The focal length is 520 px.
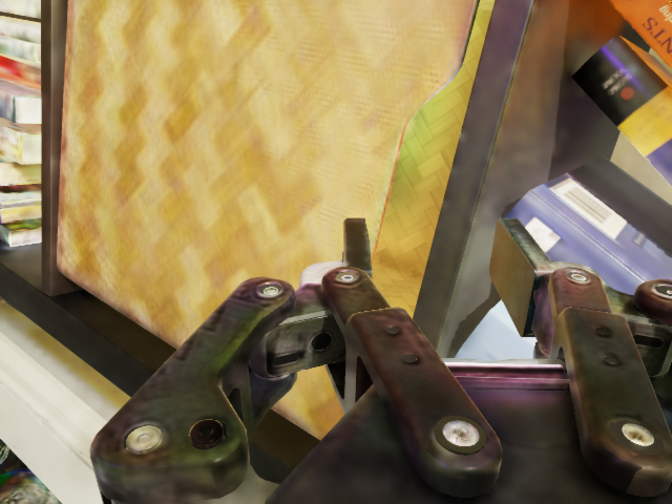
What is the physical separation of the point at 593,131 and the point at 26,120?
0.52 metres

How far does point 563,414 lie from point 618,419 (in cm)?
1.1

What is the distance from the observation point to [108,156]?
38.4cm

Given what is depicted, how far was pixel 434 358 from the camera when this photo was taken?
0.09 metres

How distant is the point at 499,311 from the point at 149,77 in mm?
269

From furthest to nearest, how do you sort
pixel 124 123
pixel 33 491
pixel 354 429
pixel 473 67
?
1. pixel 33 491
2. pixel 473 67
3. pixel 124 123
4. pixel 354 429

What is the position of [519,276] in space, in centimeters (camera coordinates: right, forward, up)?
(5.2, 14.5, -0.7)

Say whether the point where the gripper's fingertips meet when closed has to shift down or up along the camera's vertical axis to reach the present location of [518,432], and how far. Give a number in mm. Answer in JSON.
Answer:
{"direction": "down", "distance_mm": 33}

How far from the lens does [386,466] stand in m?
0.08

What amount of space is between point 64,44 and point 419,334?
417 mm

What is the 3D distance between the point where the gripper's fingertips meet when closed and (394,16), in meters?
0.13

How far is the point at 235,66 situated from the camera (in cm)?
30.2

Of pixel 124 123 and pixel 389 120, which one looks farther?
pixel 124 123

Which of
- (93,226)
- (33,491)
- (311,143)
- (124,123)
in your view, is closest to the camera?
(311,143)

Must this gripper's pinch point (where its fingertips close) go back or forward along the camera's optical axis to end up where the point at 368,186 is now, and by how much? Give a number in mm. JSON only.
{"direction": "forward", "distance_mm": 90}

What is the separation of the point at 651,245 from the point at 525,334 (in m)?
0.18

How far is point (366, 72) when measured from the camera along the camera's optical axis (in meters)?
0.25

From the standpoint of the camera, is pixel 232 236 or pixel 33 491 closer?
pixel 232 236

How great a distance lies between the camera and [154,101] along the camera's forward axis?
0.35 metres

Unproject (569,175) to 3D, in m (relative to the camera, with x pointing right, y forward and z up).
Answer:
(0.139, 0.307, 0.045)

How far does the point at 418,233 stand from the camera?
2.012 feet

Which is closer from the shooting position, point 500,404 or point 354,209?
point 500,404

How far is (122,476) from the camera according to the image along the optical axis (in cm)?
7.6

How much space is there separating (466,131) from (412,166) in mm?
388

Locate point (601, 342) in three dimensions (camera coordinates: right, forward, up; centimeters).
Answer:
(4.9, 9.5, -1.7)

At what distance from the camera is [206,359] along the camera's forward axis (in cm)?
9.7

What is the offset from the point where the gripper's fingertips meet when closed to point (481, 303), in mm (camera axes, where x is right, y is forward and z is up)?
(52, 119, -33)
